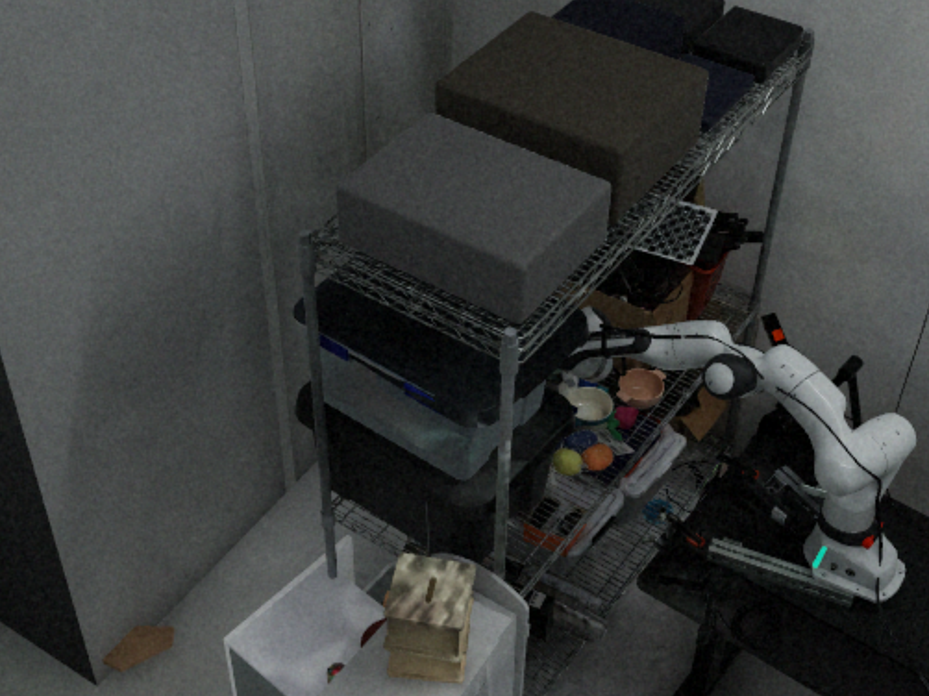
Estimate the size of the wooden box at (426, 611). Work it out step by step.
Physical span ≈ 20.2 cm
Edge pixels: (419, 655), (436, 557)
Span in pixels = √((436 - 419)² + (655 - 557)²) = 99 px
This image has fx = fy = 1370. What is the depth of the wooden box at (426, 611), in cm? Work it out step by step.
Distance from the camera = focal length · physical span / span in pixels = 1370 · 20.2 / 99 = 279.5 cm
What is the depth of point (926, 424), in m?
3.931
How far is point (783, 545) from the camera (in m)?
3.221
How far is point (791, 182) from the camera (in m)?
3.729
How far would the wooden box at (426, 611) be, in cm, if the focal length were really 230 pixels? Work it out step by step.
Distance from the camera = focal length · physical span / span in pixels = 230 · 20.2 / 99 = 46.9 cm
